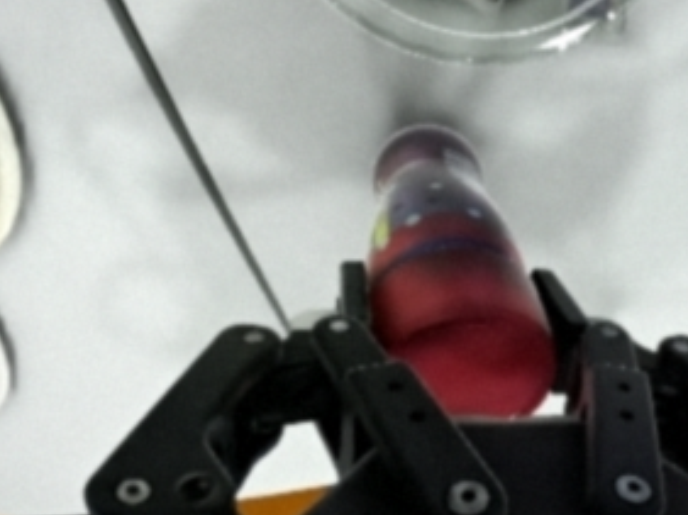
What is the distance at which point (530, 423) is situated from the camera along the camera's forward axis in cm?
9.5

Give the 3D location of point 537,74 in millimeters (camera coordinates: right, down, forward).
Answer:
(83, -79, 222)

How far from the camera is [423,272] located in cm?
14.1

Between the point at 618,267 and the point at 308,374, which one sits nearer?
the point at 308,374

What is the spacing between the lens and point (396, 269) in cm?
14.9

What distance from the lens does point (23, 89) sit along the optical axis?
0.222m

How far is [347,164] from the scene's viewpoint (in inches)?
9.74

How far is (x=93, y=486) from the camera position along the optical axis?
73 millimetres

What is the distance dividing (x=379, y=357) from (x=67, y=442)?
35.9 centimetres

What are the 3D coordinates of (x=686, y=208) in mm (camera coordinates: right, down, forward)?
(180, -28, 256)

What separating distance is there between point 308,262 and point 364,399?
0.617ft

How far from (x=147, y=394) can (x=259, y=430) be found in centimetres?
24.5

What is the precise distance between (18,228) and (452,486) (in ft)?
0.899

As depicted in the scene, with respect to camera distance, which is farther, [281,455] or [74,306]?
[281,455]

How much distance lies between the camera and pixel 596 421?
0.086 m

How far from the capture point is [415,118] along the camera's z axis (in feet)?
0.770

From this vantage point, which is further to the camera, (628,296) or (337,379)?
(628,296)

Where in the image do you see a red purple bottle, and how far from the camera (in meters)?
[440, 213], 0.158 meters
